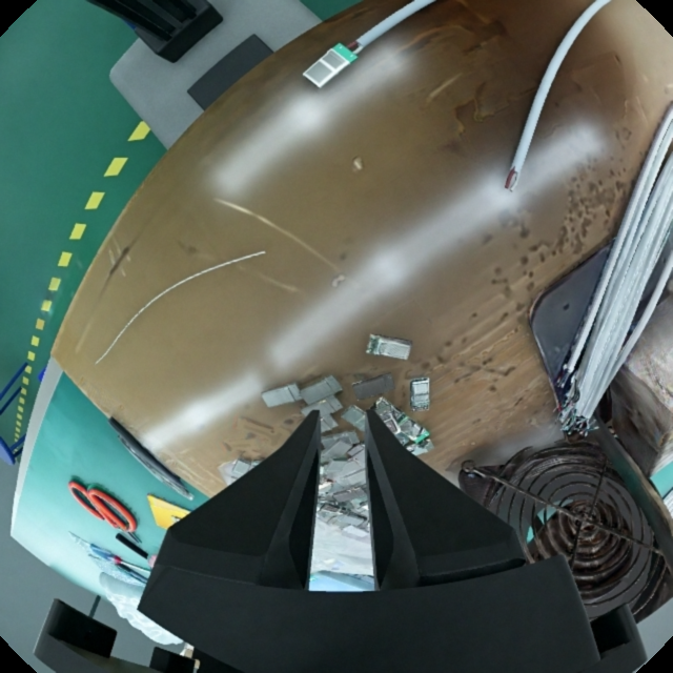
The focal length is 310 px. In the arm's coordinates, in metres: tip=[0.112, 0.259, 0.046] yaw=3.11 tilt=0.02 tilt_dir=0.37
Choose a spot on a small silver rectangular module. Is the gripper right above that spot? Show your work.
Small silver rectangular module: pixel (422, 402)
Going straight down, the gripper lands at: (343, 394)
Offset right in the picture ≈ 0.034 m
Offset up in the picture ≈ -0.002 m
Picture right, in the arm's axes = (cos(yaw), sin(yaw)) = (cos(3.11), sin(3.11)) = (-1.000, 0.032)
Picture up, in the arm's axes = (-sin(yaw), cos(yaw)) = (-0.032, -1.000)
Move = offset right × picture right + offset up × picture up = 0.034 × (-1.000, 0.032) + (-0.002) × (-0.032, -1.000) = (-0.034, 0.003) m
Target = tip + move = (0.112, 0.259) + (-0.034, 0.003) = (0.078, 0.262) m
Distance to move = √((-0.034)² + 0.003²) = 0.034 m
Lined up (within 0.02 m)? 0.034 ≥ 0.02, so no
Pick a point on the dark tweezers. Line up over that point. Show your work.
Dark tweezers: pixel (150, 465)
Going straight down, the gripper lands at: (343, 394)
Offset right in the picture ≈ -0.124 m
Offset up in the picture ≈ -0.066 m
Picture right, in the arm's axes = (cos(yaw), sin(yaw)) = (cos(3.11), sin(3.11)) = (-1.000, 0.032)
Picture up, in the arm's axes = (-sin(yaw), cos(yaw)) = (-0.032, -1.000)
Move = offset right × picture right + offset up × picture up = -0.124 × (-1.000, 0.032) + (-0.066) × (-0.032, -1.000) = (0.126, 0.062) m
Target = tip + move = (0.112, 0.259) + (0.126, 0.062) = (0.238, 0.321) m
Distance to move = √(0.126² + 0.062²) = 0.140 m
Lined up before the move (within 0.02 m)? 0.140 ≥ 0.02, so no
